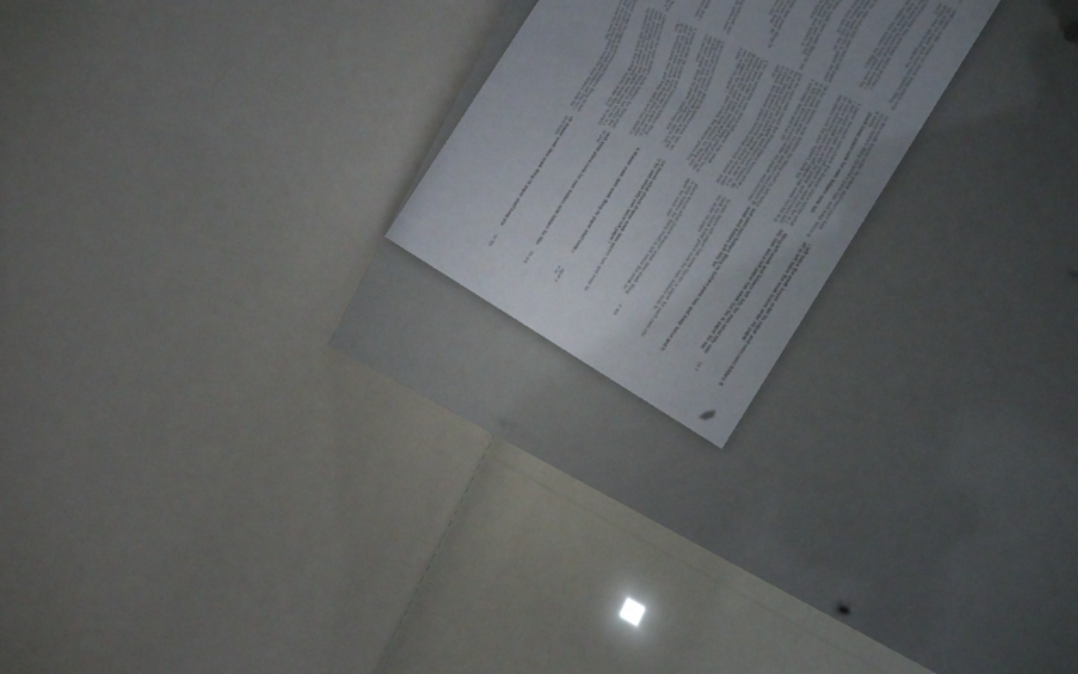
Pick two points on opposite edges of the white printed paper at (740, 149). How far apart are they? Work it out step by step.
Physical size: about 21.0 cm
Endpoints: (527, 16), (860, 224)
Size in pixels = sqrt((860 - 527)^2 + (224 - 16)^2) = 393 px
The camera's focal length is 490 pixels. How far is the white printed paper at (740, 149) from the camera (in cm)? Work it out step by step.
Depth = focal length * physical size / size in pixels = 490 * 21.0 / 393 = 26.2 cm
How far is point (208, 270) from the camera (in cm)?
18.3
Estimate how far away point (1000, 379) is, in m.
0.227
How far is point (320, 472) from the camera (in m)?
0.340
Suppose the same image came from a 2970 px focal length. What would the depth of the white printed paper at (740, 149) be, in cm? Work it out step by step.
Depth = focal length * physical size / size in pixels = 2970 * 21.0 / 393 = 158.7 cm
